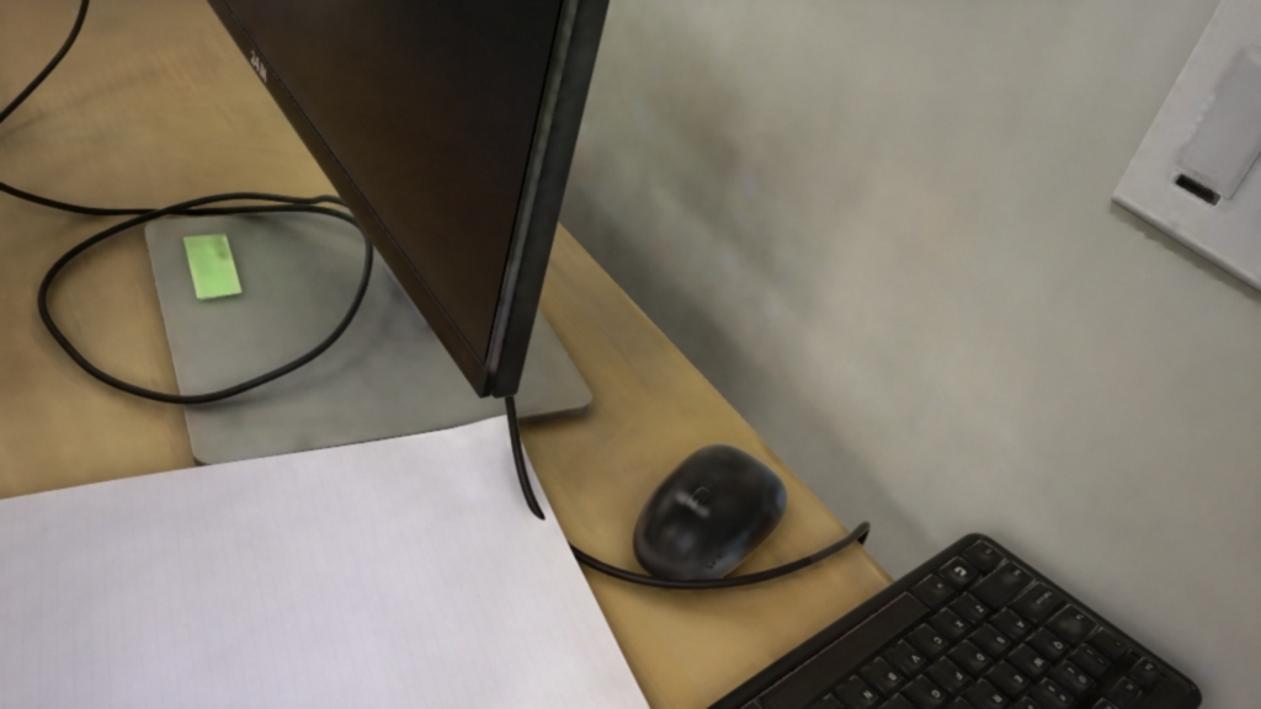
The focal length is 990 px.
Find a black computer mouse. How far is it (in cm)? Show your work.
Pixel: (711, 512)
Edge pixels: (665, 476), (747, 558)
Size in pixels = √((747 − 665)² + (558 − 476)²) = 116 px
Real size ≈ 6.2 cm
Depth = focal length × real size / size in pixels = 990 × 6.2 / 116 = 52.9 cm
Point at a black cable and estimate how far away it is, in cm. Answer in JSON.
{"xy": [89, 368], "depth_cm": 55.5}
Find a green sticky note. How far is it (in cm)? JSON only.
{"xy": [202, 260], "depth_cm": 63.8}
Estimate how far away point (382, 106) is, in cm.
38.7
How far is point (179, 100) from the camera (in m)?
0.815
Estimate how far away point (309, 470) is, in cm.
52.1
